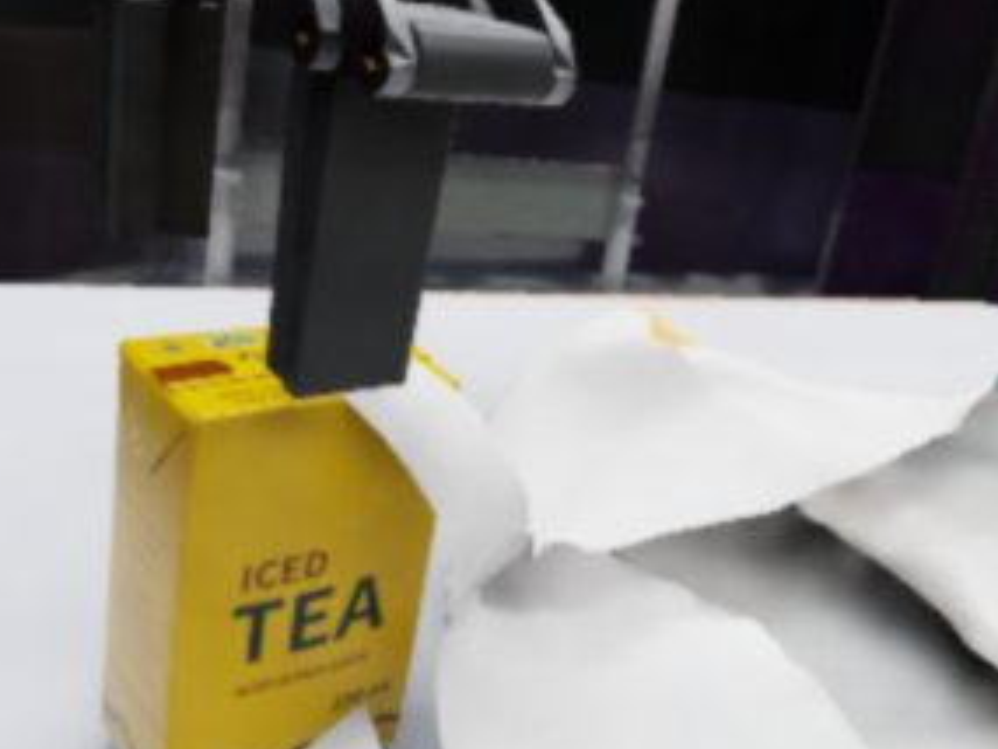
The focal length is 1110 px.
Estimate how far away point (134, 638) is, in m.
0.25
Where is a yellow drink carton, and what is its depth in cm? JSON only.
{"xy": [327, 533], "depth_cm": 24.4}
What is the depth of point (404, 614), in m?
0.27
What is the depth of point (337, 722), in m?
0.27
